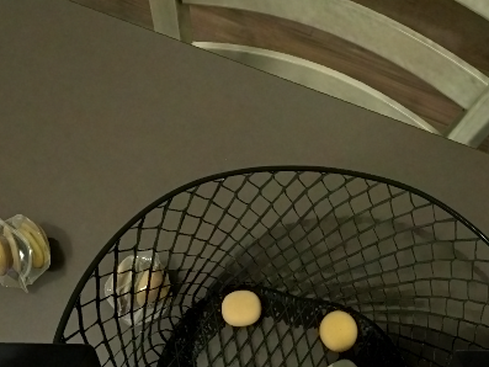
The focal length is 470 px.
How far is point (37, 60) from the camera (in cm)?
35.6
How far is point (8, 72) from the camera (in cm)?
34.8
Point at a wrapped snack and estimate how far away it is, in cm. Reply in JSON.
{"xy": [11, 248], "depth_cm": 26.3}
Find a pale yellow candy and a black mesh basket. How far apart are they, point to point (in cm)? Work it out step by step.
Pale yellow candy: pixel (234, 308), depth ≈ 28.1 cm
Black mesh basket: pixel (166, 363), depth ≈ 27.4 cm
Difference across the image ≈ 4.9 cm
Depth difference = 28.1 - 27.4 = 0.7 cm
Total distance = √(difference across the image² + depth difference²) = √(4.9² + 0.7²) = 4.9 cm
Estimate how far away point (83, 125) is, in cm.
33.7
